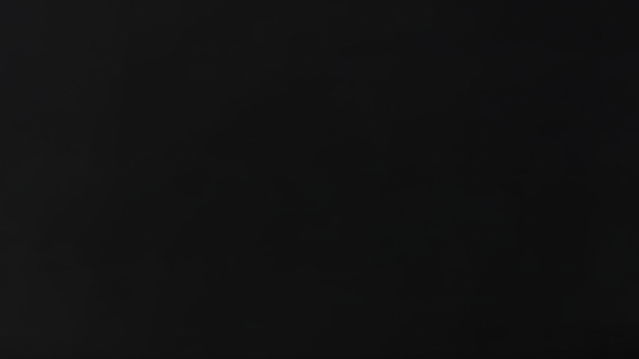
depth of the point at (223,282): 15 cm
camera range to the point at (367,195): 15 cm
the point at (367,195)–the point at (284,184) distance: 1 cm
the point at (365,79) camera range: 16 cm
